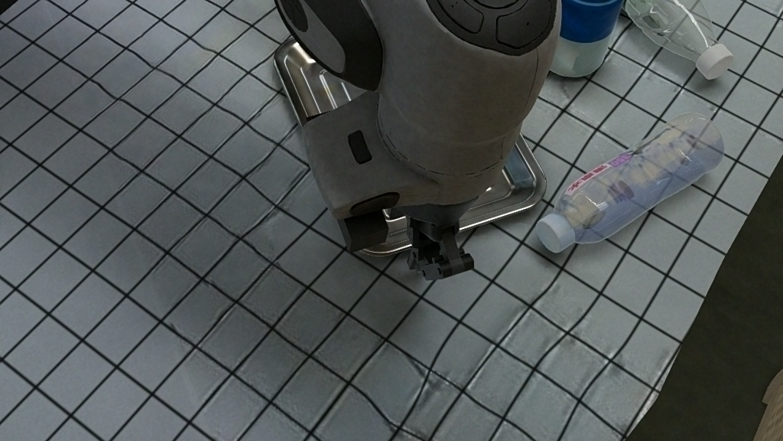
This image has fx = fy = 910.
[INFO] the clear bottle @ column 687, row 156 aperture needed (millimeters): 52
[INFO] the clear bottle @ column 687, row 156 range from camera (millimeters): 772
